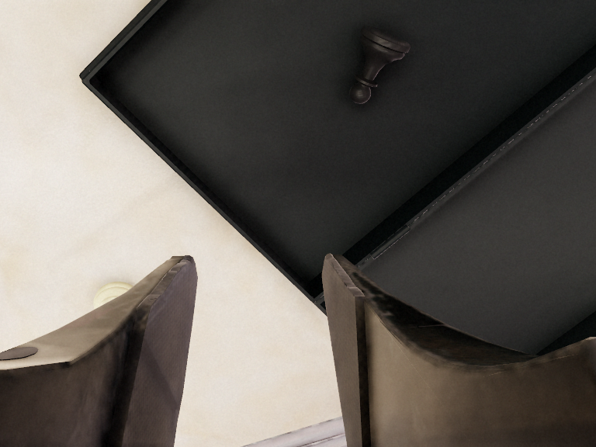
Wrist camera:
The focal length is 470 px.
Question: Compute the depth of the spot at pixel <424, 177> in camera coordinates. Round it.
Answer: Depth: 25 centimeters.

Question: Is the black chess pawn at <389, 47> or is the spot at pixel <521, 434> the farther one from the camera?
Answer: Looks like the black chess pawn at <389, 47>.

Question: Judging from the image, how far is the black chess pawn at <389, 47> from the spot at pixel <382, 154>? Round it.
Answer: They're about 6 centimeters apart.

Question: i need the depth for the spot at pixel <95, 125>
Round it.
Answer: About 21 centimeters from the camera.

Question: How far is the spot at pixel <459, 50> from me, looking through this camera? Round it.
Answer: It's roughly 23 centimeters from the lens.

